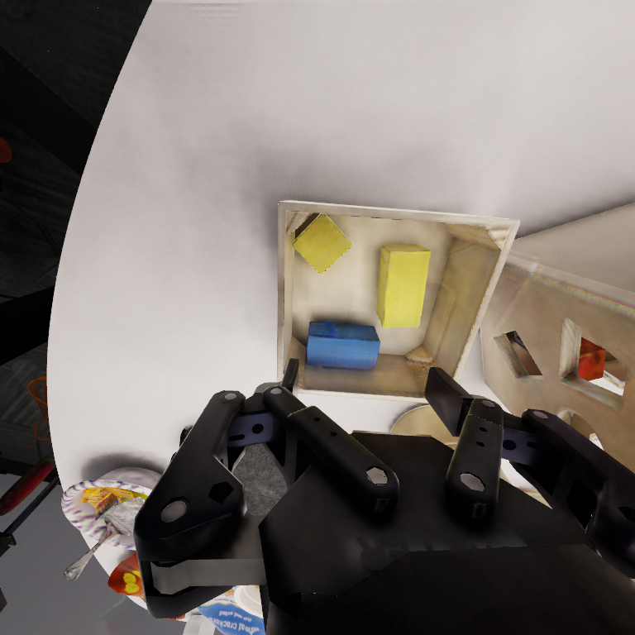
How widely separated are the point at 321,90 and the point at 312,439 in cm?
20.2

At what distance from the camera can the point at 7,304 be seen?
355 millimetres

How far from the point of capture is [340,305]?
22.1 centimetres

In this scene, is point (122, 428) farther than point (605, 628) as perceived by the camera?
Yes

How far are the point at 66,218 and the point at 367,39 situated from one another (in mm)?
1210

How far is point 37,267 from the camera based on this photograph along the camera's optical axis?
98.3 cm

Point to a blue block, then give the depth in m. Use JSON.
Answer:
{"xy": [365, 341], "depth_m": 0.203}

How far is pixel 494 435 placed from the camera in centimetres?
8.6

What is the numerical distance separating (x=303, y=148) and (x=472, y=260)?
0.14 m

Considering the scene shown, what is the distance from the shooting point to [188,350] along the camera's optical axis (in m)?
0.25

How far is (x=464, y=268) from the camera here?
177 mm

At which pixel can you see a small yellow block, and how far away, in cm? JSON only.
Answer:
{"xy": [332, 241], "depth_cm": 17.1}

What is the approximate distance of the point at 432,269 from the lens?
0.20m

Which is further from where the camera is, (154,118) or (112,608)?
(112,608)

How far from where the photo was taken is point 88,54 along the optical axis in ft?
2.34

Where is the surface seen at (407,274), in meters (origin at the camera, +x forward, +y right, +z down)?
(0.179, 0.064, -0.030)

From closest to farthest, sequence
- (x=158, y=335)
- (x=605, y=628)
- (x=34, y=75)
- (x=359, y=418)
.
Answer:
(x=605, y=628), (x=158, y=335), (x=359, y=418), (x=34, y=75)

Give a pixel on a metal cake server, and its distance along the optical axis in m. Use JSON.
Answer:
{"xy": [126, 509], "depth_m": 0.307}

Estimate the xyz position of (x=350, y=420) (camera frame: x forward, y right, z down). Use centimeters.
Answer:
(28.5, 3.8, 11.6)

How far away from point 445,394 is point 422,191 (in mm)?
143
